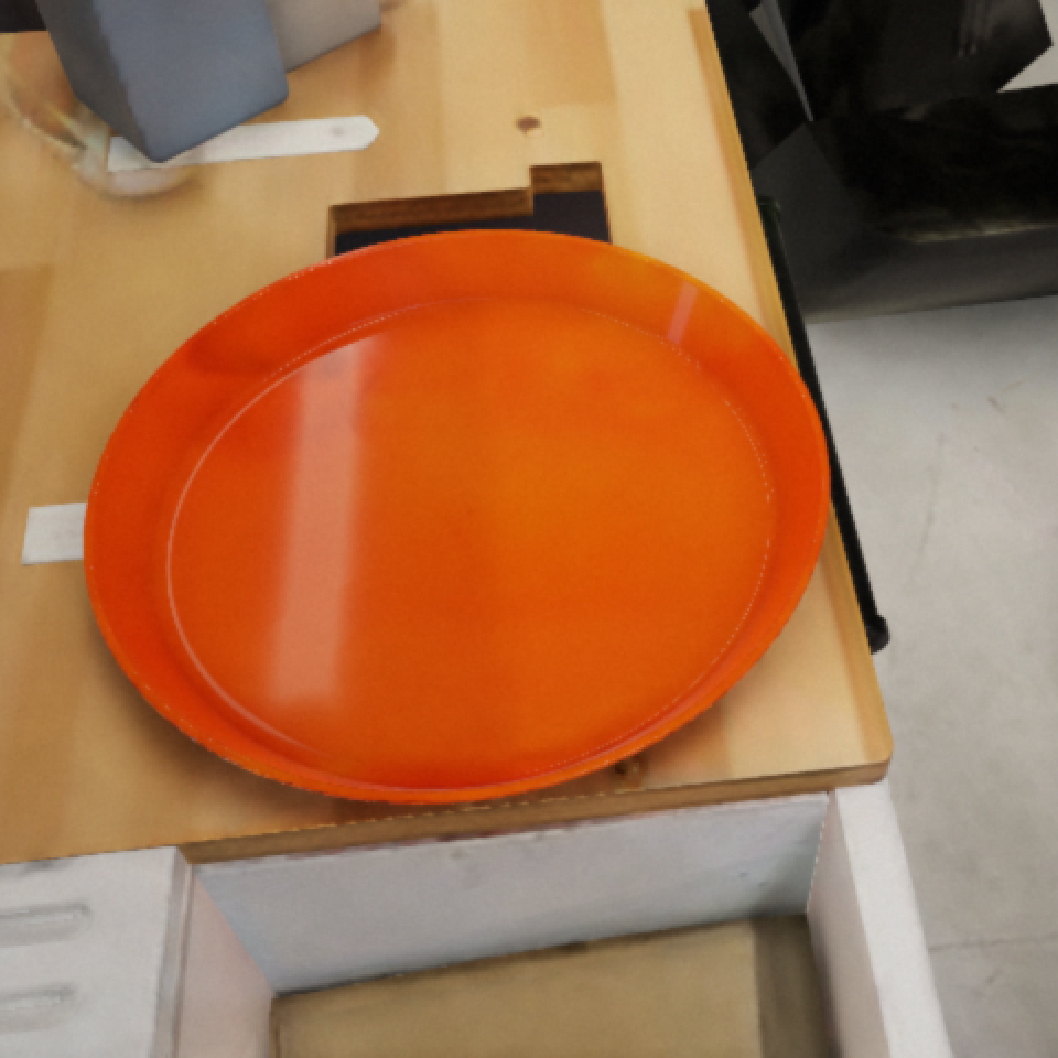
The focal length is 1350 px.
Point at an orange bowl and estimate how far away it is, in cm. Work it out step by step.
Position in the image: (322, 457)
Endpoints: (86, 578), (828, 455)
Apparent span = sqrt((828 - 86)**2 + (578 - 455)**2) = 752 px
Actual span ~ 18.5 cm
Depth = focal length * actual span / apparent span = 1350 * 18.5 / 752 = 33.2 cm
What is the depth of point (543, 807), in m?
0.308
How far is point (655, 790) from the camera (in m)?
0.308
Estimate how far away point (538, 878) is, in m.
0.334
